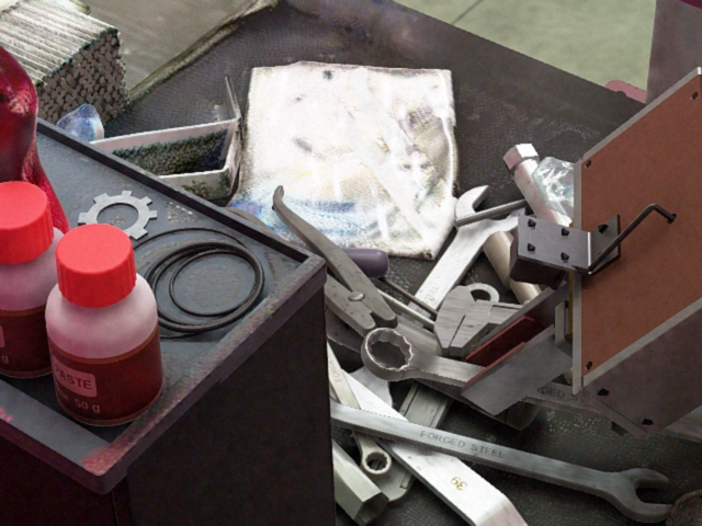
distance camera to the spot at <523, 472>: 89.9 centimetres
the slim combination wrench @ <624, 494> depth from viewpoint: 89.2 centimetres
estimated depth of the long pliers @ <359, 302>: 94.3 centimetres
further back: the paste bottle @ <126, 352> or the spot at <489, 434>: the spot at <489, 434>
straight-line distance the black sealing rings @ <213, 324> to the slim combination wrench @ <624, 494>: 28.5 centimetres
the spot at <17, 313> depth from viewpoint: 65.9 centimetres
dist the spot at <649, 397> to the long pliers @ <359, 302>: 20.6 centimetres
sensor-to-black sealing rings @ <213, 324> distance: 69.5 centimetres
